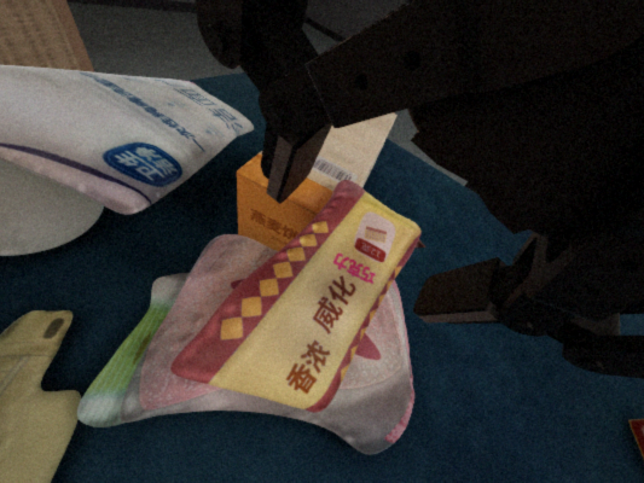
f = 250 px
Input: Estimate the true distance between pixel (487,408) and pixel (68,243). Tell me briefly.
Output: Around 31.1 cm.
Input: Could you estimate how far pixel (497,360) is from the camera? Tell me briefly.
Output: The camera is 19.2 cm from pixel (497,360).
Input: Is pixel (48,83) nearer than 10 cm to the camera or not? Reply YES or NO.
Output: NO
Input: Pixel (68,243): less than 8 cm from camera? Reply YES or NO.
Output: NO
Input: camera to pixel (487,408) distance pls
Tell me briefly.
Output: About 16.7 cm.
